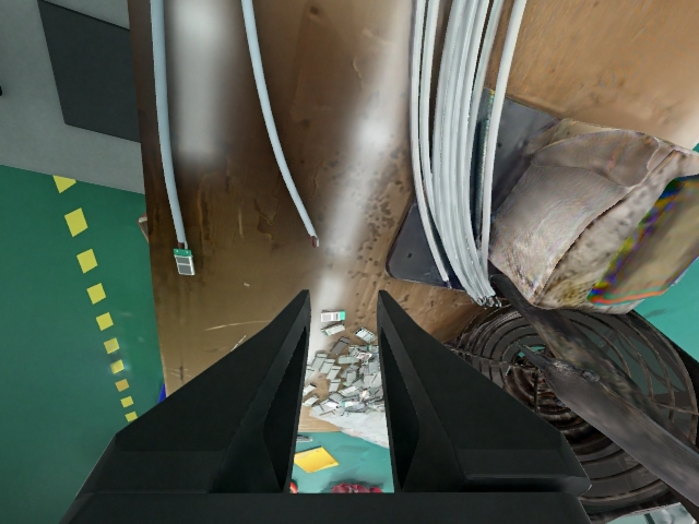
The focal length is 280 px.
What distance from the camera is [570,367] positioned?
91 mm

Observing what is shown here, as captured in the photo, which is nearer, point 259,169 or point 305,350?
point 305,350

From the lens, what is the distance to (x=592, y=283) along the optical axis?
0.422ft

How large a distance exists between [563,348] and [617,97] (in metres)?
0.12

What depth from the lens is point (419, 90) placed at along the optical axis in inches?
4.85

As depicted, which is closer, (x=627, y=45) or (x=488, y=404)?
(x=488, y=404)

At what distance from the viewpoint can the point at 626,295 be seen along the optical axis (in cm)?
13.0

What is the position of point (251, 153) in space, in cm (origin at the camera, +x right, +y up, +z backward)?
(-4.5, 5.0, -13.0)

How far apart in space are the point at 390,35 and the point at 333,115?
1.41 inches

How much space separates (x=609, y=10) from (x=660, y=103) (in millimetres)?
59

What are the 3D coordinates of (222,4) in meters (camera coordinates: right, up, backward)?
(-0.045, 0.090, -0.100)

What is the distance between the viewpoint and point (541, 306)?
0.432ft

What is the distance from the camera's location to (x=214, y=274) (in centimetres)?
16.6

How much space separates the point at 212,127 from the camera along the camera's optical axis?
0.398ft

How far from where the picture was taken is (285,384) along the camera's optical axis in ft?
0.32

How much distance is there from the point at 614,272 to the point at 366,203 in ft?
0.37

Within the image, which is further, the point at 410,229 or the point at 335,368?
the point at 335,368
